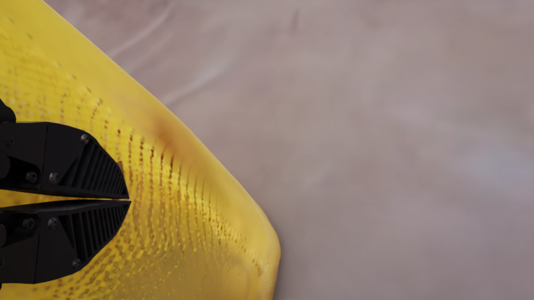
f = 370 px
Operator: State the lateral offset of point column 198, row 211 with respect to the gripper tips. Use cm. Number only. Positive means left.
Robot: -1.7
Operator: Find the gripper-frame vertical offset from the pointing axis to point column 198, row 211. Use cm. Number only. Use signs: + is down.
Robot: 1.0
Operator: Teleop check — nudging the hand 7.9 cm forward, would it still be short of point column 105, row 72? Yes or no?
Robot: no
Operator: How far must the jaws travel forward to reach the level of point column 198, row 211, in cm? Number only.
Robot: 10.9
